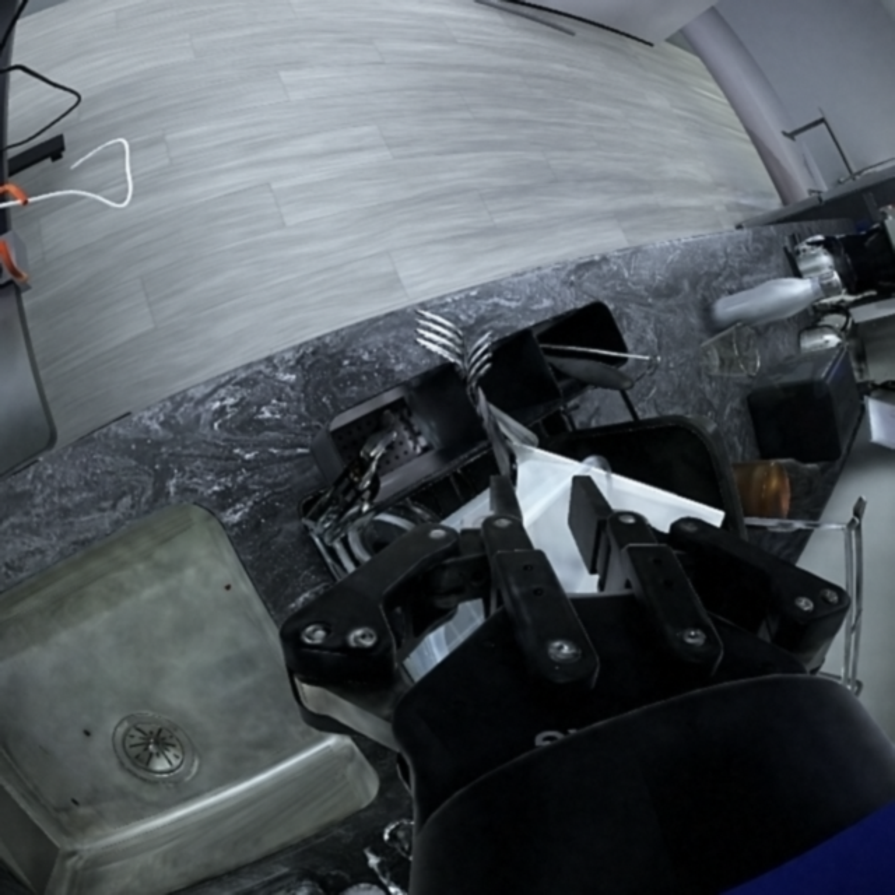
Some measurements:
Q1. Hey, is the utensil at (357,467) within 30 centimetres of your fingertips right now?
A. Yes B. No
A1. A

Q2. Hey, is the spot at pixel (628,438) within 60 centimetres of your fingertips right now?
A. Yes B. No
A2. A

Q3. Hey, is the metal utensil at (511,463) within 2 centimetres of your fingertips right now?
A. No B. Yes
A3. A

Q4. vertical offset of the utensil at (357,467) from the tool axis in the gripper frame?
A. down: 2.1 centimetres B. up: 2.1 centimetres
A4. A

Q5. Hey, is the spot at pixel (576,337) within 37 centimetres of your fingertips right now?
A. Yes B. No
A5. A

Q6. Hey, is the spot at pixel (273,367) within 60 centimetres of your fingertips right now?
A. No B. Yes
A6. B

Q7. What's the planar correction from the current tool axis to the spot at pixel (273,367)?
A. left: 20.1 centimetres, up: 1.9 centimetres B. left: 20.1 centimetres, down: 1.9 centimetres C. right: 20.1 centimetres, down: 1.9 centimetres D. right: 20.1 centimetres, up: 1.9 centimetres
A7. A

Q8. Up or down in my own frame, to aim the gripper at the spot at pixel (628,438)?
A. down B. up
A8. A

